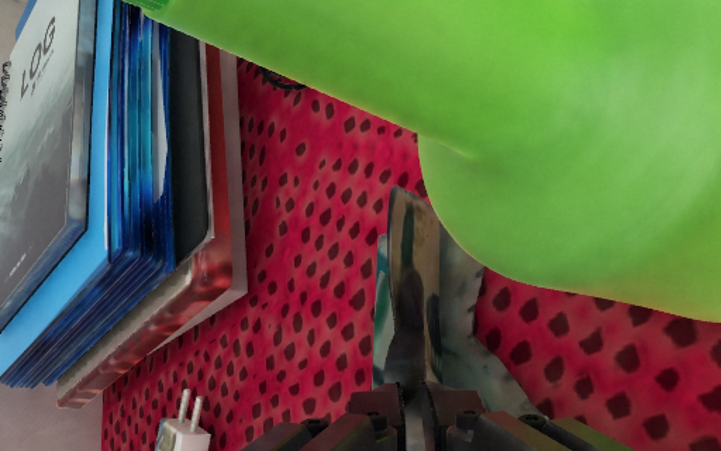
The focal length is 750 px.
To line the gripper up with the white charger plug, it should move 4 inches left and 3 inches down.
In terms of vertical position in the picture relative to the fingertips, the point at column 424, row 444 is further down.
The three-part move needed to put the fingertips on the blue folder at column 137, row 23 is 6 inches left, 6 inches up and 9 inches forward.
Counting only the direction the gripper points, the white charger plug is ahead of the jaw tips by 6 inches.
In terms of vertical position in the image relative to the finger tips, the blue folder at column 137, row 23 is further up.
